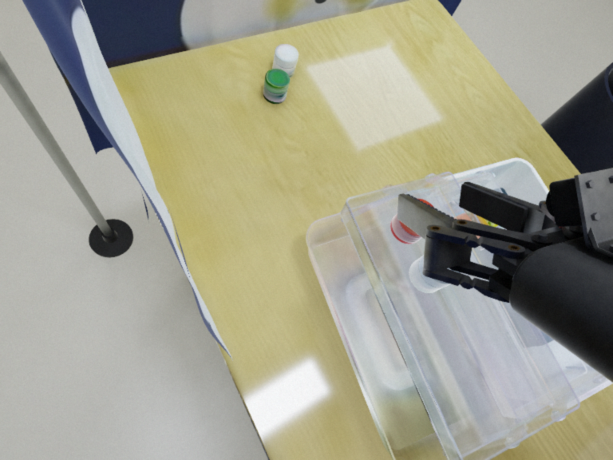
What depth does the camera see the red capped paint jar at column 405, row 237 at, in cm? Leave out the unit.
36.5

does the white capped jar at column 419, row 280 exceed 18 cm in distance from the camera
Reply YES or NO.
YES

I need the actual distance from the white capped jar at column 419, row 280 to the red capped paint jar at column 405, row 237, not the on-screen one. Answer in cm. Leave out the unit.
4.2

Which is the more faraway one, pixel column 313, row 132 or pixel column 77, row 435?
pixel column 77, row 435

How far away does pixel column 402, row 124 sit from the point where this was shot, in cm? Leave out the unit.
58.0

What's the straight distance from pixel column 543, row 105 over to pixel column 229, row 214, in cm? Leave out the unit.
186.3

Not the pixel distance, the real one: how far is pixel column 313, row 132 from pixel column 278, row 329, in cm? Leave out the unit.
27.2

